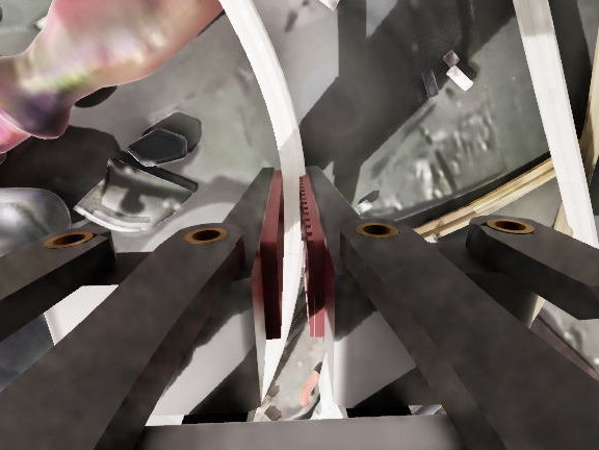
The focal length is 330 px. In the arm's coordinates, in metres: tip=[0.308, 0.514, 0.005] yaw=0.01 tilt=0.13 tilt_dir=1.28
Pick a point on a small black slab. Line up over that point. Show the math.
Small black slab: pixel (150, 147)
Spot straight below the gripper: (289, 192)
Error right in the image ≈ -0.053 m
Error up in the image ≈ 0.020 m
Image right, in the arm's axes = (cos(yaw), sin(yaw)) = (cos(0.01), sin(0.01)) = (1.000, 0.010)
Image up, in the arm's axes = (-sin(yaw), cos(yaw)) = (-0.010, 1.000)
Move = error right × image right + error up × image up = -0.053 × (1.000, 0.010) + 0.020 × (-0.010, 1.000) = (-0.053, 0.019) m
Target = tip + move = (0.308, 0.514) + (-0.053, 0.019) = (0.255, 0.533) m
Distance to move = √((-0.053)² + 0.019²) = 0.056 m
Lined up to begin with (within 0.02 m)? 0.056 ≥ 0.02, so no
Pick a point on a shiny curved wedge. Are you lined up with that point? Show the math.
Shiny curved wedge: pixel (152, 200)
Spot straight below the gripper: (289, 192)
Error right in the image ≈ -0.057 m
Error up in the image ≈ -0.001 m
Image right, in the arm's axes = (cos(yaw), sin(yaw)) = (cos(0.01), sin(0.01)) = (1.000, 0.010)
Image up, in the arm's axes = (-sin(yaw), cos(yaw)) = (-0.010, 1.000)
Move = error right × image right + error up × image up = -0.057 × (1.000, 0.010) + (-0.001) × (-0.010, 1.000) = (-0.057, -0.002) m
Target = tip + move = (0.308, 0.514) + (-0.057, -0.002) = (0.251, 0.512) m
Distance to move = √((-0.057)² + (-0.002)²) = 0.057 m
Lined up (within 0.02 m)? 0.057 ≥ 0.02, so no
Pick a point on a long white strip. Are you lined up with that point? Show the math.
Long white strip: pixel (544, 67)
Spot straight below the gripper: (289, 192)
Error right in the image ≈ 0.091 m
Error up in the image ≈ 0.043 m
Image right, in the arm's axes = (cos(yaw), sin(yaw)) = (cos(0.01), sin(0.01)) = (1.000, 0.010)
Image up, in the arm's axes = (-sin(yaw), cos(yaw)) = (-0.010, 1.000)
Move = error right × image right + error up × image up = 0.091 × (1.000, 0.010) + 0.043 × (-0.010, 1.000) = (0.091, 0.044) m
Target = tip + move = (0.308, 0.514) + (0.091, 0.044) = (0.399, 0.558) m
Distance to move = √(0.091² + 0.044²) = 0.101 m
Lined up (within 0.02 m)? 0.101 ≥ 0.02, so no
